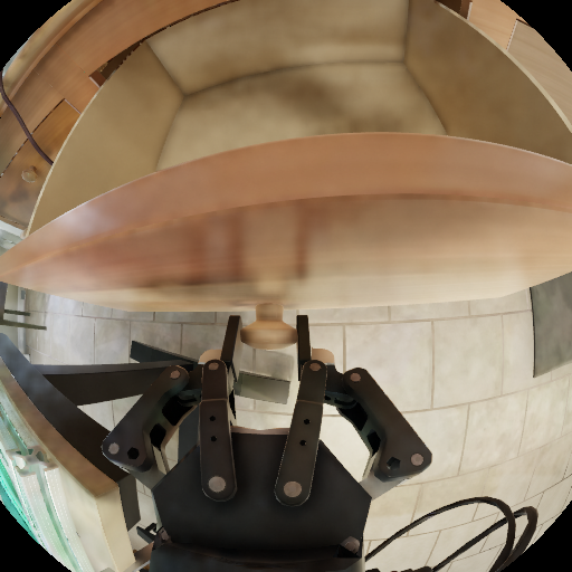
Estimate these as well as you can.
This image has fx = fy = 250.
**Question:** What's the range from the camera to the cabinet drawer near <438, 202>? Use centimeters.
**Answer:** 4cm

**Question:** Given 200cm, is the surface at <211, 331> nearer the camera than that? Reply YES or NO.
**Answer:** YES

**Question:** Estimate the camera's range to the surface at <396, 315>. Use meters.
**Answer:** 0.76m

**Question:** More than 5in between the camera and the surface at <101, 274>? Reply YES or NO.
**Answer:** NO

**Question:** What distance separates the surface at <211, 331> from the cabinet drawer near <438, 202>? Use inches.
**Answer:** 36in

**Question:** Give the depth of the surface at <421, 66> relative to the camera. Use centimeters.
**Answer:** 19cm

